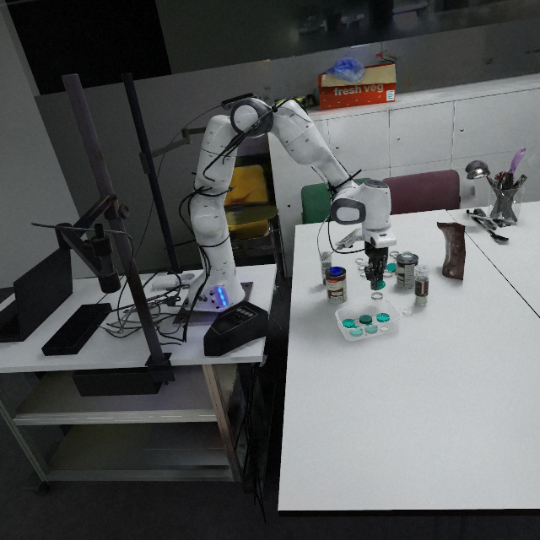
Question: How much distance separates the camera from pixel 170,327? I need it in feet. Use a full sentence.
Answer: From the look of it, pixel 170,327 is 4.6 feet from the camera.

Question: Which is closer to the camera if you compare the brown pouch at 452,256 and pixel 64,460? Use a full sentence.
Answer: In the depth comparison of the brown pouch at 452,256 and pixel 64,460, the closer one is the brown pouch at 452,256.

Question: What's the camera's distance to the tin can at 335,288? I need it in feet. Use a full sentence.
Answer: The depth of the tin can at 335,288 is 4.5 feet.

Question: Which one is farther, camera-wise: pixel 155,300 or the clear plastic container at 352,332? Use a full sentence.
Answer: In terms of distance to the camera, between pixel 155,300 and the clear plastic container at 352,332 the larger belongs to pixel 155,300.

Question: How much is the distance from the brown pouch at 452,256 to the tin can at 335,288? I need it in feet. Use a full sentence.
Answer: From the brown pouch at 452,256 to the tin can at 335,288 it is 1.4 feet.

